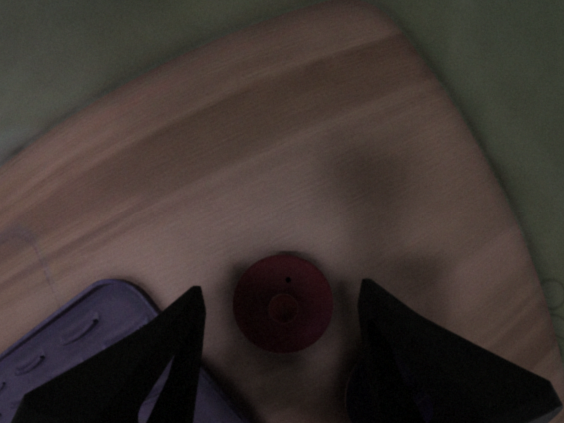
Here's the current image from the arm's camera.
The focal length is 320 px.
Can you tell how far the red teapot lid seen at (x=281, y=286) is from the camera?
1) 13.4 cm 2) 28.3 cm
1) 13.4 cm
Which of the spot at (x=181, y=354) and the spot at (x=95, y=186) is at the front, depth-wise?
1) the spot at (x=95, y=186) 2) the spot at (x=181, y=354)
2) the spot at (x=181, y=354)
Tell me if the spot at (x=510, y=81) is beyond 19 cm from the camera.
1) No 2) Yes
1) No
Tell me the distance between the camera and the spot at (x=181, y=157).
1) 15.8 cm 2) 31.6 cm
1) 15.8 cm
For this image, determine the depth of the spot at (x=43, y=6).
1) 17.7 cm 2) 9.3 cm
2) 9.3 cm
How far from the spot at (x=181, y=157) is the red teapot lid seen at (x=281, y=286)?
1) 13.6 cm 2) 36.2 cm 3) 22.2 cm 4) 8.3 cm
4) 8.3 cm
